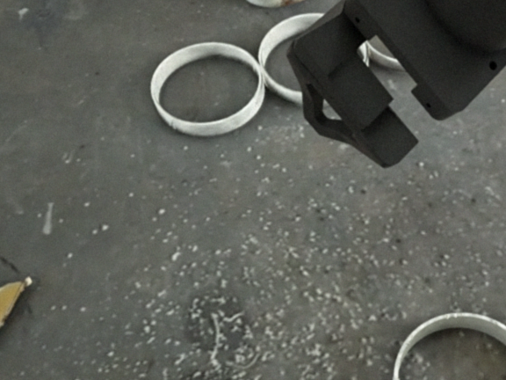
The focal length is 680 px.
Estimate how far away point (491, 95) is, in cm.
47.0
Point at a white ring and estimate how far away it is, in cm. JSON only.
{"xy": [169, 63], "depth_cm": 47.7}
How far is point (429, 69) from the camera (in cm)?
27.4
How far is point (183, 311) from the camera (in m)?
0.39
